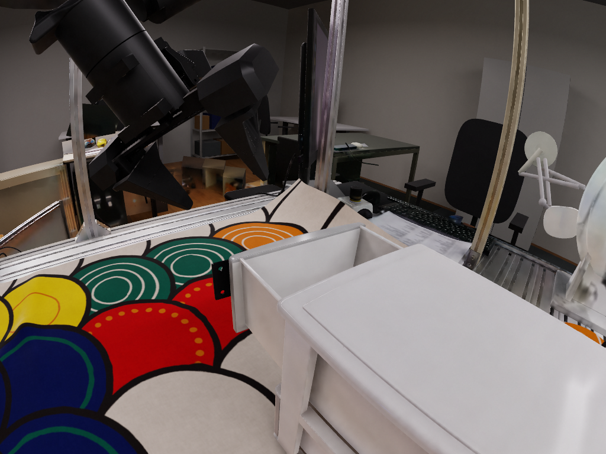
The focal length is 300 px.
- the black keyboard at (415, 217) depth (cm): 83.3
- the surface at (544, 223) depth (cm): 57.2
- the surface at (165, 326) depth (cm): 40.0
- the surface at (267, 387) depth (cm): 32.6
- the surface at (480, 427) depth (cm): 10.0
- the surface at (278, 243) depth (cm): 28.0
